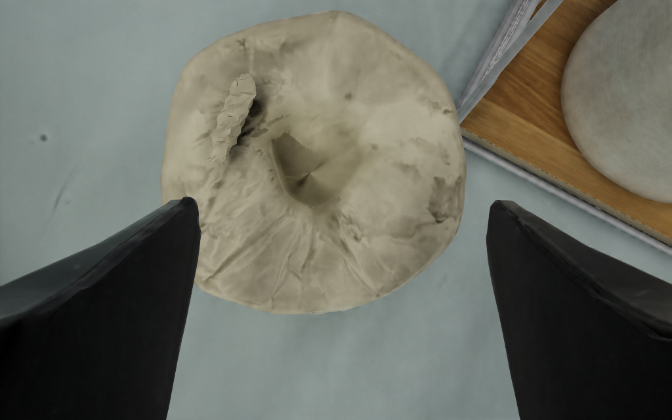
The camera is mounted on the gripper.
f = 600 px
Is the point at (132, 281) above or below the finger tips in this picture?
below
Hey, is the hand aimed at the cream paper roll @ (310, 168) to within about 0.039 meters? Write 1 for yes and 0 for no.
0
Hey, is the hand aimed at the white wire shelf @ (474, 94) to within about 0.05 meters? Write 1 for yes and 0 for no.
0
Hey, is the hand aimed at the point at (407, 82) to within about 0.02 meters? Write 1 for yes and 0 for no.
0
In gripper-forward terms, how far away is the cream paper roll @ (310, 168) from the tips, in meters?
0.061 meters
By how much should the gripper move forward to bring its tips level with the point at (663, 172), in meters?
0.086 meters
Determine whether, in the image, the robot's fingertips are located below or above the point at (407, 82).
below
